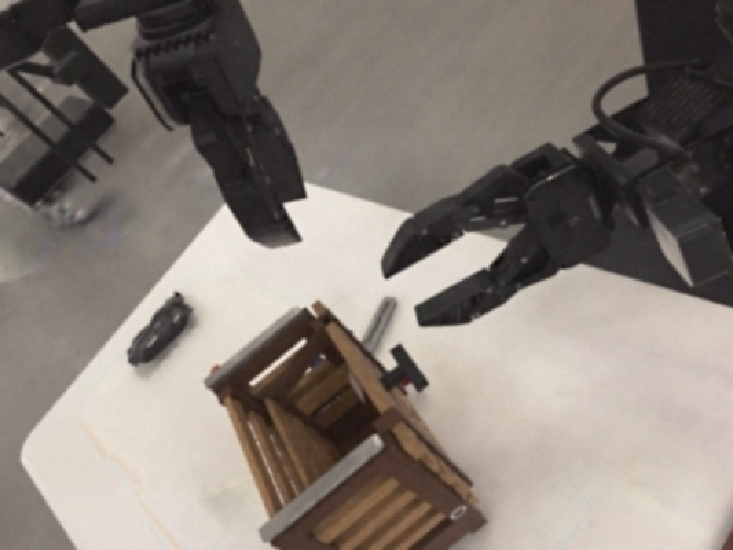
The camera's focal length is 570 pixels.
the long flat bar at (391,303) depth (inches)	28.7
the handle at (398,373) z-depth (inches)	18.4
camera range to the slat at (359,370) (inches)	17.2
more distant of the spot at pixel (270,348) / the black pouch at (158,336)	black pouch at (158,336)
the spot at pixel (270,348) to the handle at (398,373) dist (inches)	4.3
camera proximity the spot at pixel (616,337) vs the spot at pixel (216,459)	spot at pixel (616,337)
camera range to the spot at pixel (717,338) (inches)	20.7
